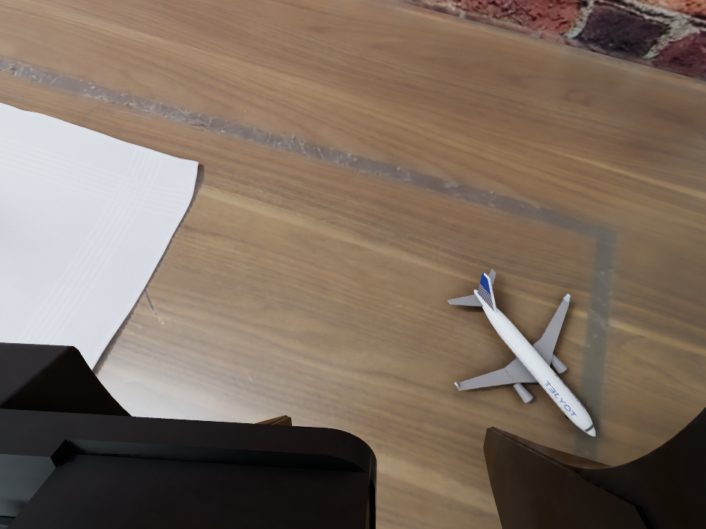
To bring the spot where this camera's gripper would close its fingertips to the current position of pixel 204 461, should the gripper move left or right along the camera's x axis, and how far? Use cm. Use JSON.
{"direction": "left", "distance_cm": 2.7}

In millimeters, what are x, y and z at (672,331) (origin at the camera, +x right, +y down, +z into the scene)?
(285, 60, 352)

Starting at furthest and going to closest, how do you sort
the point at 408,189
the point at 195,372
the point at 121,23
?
the point at 121,23, the point at 408,189, the point at 195,372

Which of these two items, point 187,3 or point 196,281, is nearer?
point 196,281

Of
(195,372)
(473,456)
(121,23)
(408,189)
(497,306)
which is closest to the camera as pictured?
(473,456)

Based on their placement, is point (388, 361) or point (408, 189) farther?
point (408, 189)

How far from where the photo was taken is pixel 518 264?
0.378 metres

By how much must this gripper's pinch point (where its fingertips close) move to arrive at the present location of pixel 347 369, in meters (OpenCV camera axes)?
(-0.017, 0.025, 0.185)

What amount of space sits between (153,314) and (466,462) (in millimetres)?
284

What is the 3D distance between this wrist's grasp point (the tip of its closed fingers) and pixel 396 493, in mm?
185

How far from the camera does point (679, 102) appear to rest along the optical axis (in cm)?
46.1

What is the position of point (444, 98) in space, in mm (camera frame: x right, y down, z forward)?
(104, -188, 459)

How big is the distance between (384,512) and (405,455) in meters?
0.041

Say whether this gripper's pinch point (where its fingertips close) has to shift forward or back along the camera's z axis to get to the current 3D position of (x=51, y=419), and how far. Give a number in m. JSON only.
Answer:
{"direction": "back", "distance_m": 0.112}

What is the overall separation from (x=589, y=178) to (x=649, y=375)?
0.201 metres

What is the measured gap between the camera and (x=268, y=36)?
495 mm

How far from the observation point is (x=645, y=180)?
417 millimetres

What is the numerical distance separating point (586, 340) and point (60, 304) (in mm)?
453

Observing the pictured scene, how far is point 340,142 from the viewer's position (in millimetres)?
433

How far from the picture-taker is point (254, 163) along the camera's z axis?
421 mm

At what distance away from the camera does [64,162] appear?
1.367 feet

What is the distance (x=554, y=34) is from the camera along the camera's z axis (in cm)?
49.8

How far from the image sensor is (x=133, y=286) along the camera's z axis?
0.365m

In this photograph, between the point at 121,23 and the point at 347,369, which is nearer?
the point at 347,369

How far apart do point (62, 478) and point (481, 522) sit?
0.331m

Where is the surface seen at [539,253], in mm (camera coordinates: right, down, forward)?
(178, -11, 383)

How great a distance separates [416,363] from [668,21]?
46.2 cm
